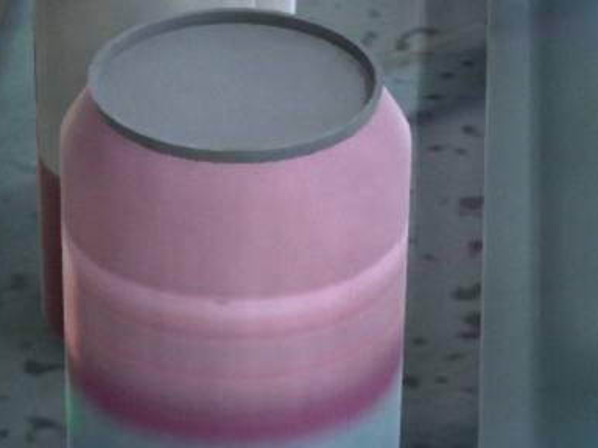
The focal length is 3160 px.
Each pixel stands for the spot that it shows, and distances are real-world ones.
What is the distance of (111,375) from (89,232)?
0.03m

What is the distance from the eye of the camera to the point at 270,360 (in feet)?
1.91

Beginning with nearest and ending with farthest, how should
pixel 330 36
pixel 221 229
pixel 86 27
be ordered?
pixel 221 229
pixel 330 36
pixel 86 27

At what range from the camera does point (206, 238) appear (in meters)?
0.57

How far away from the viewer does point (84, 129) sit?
58.1cm

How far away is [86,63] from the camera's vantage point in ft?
2.16

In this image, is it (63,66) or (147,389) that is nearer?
(147,389)

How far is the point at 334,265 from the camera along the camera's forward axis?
22.67 inches

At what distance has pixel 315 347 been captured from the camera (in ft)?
1.91

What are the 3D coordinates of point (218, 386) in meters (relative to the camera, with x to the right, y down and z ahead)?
(-0.015, 0.030, 0.583)

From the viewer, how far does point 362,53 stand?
1.954 feet

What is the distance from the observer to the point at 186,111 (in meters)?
0.58

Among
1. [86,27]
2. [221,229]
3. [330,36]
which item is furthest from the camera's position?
[86,27]

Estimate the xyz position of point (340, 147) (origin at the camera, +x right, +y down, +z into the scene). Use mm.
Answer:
(7, -14, 572)

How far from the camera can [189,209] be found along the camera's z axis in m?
0.56

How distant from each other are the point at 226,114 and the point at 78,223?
0.03 metres

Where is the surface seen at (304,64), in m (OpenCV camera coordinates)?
(0.001, -0.030, 0.596)

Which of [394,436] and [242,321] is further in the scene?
[394,436]

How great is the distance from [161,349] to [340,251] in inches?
1.50

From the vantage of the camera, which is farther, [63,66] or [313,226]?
[63,66]

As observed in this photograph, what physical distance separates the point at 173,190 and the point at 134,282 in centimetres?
2.1

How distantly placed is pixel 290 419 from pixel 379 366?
22mm

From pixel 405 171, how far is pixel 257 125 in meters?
0.03
